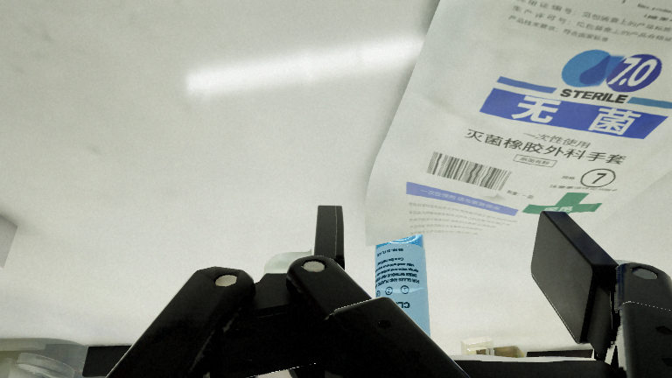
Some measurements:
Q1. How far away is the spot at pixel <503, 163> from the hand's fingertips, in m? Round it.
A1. 0.10m from the fingertips.

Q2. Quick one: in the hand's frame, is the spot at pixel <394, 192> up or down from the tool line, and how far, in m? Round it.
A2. You'd move 0.03m down.

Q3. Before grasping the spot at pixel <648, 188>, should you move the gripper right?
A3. Yes.

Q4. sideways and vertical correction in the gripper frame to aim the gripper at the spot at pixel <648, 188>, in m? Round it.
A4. It's 0.14m right and 0.03m down.

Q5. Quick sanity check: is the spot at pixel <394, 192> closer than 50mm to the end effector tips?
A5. No.

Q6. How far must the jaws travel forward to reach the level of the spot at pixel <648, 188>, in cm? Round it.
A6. About 12cm along the axis.

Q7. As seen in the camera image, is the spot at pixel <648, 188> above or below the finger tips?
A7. The spot at pixel <648, 188> appears above the finger tips in the camera image.

